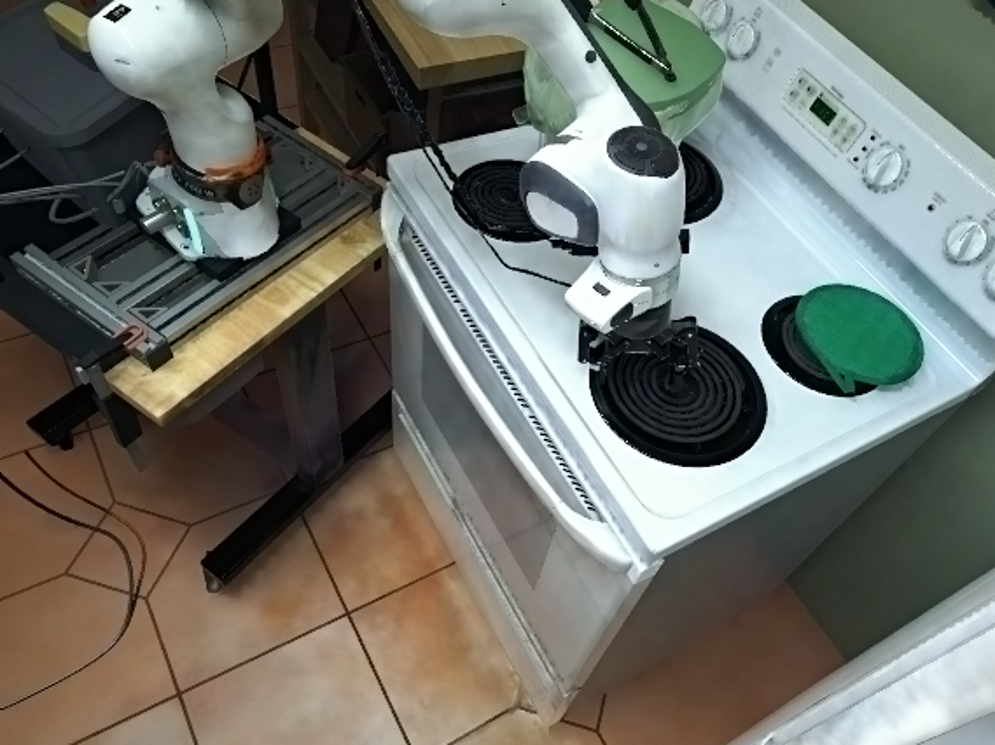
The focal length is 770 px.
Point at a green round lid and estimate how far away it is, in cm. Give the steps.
Position in the image: (840, 340)
Edge pixels: (820, 286), (899, 382)
Size in pixels = sqrt((899 - 820)^2 + (382 - 286)^2) = 124 px
Actual size: about 19.1 cm
Depth = focal length * actual size / size in pixels = 770 * 19.1 / 124 = 118.6 cm
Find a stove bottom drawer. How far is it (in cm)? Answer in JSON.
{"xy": [532, 675], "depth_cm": 152.4}
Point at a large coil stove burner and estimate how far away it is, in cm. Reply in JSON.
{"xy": [684, 415], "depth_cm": 100.0}
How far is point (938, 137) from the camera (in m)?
1.043
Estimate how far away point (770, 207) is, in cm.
129.0
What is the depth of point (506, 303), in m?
1.075
